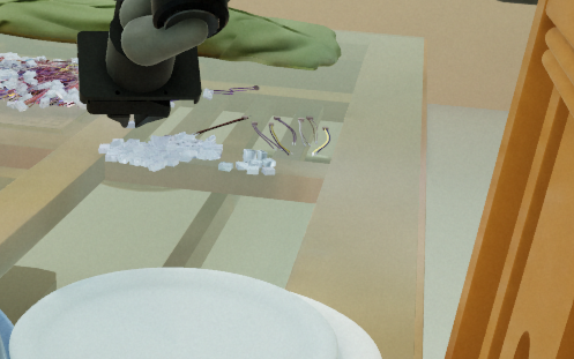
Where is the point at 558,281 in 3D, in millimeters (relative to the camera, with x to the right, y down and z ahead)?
(104, 39, 364)

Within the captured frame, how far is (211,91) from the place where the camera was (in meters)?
1.040

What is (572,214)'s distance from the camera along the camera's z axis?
1.197 feet

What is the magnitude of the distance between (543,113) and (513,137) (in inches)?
0.80

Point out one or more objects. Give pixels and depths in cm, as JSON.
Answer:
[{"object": "green cloth", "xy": [29, 14], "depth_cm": 130.0}]

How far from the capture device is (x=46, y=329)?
43.9 centimetres

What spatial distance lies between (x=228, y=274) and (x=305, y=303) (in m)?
0.050

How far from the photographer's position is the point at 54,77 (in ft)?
3.316

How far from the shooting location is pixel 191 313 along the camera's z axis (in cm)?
46.5

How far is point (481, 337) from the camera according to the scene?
554 mm

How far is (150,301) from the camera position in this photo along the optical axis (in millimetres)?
474

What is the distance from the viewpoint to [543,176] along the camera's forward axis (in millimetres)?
453

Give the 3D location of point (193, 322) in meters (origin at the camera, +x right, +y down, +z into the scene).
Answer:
(-0.045, 0.069, 0.456)
